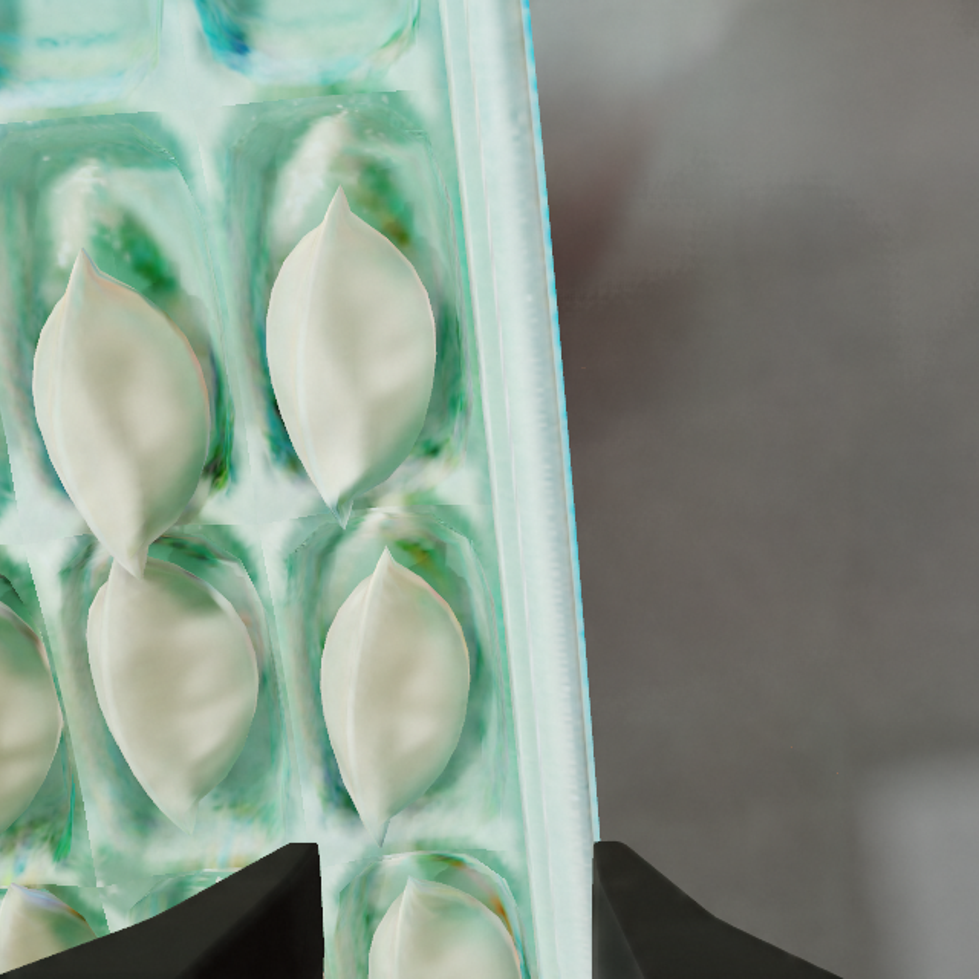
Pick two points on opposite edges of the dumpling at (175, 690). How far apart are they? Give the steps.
Real size ≈ 2.6 cm
Edges: (102, 709), (258, 671)
Apparent size = √((258 - 102)² + (709 - 671)²) = 161 px
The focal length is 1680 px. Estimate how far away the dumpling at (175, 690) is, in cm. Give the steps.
Depth = focal length · real size / apparent size = 1680 · 2.6 / 161 = 27.1 cm
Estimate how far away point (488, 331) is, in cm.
24.0
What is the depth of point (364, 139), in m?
0.249
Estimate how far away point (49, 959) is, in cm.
10.9
